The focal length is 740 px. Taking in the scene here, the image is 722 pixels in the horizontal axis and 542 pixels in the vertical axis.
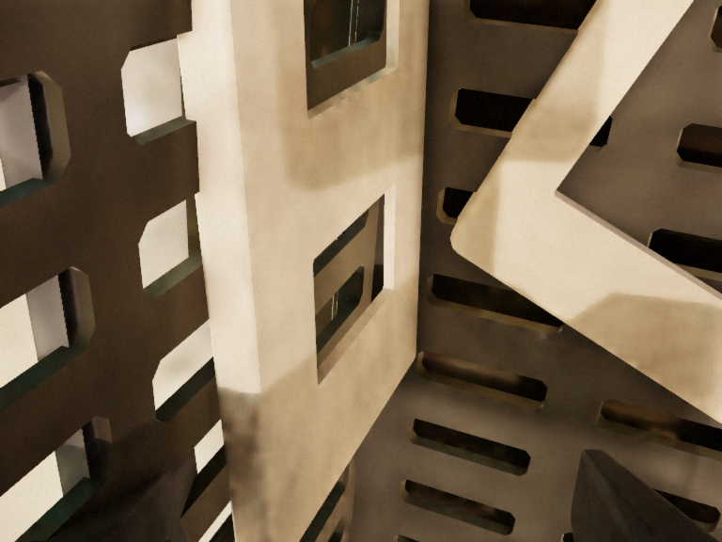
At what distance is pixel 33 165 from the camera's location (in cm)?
6.6

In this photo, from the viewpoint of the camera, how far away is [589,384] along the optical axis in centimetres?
15.8

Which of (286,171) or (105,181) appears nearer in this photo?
(105,181)

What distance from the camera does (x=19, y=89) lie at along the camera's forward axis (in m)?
0.063

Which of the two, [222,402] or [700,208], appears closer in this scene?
[222,402]

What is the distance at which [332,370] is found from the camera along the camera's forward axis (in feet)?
0.406

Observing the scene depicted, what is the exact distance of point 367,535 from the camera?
206mm

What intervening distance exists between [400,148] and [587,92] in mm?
34

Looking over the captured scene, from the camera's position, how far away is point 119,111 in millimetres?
71

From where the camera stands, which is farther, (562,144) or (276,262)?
(562,144)

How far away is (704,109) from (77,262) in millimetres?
105

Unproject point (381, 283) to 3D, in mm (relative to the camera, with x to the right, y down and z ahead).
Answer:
(5, 3, 167)

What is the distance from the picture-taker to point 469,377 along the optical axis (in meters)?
0.212

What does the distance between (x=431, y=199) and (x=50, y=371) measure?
0.313 ft

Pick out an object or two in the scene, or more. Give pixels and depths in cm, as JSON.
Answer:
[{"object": "white cover plate", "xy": [232, 92], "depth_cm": 8.1}]

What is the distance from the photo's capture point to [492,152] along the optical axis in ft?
0.470

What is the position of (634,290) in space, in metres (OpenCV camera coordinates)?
(0.052, 0.004, 0.141)

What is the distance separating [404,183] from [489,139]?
0.73 inches
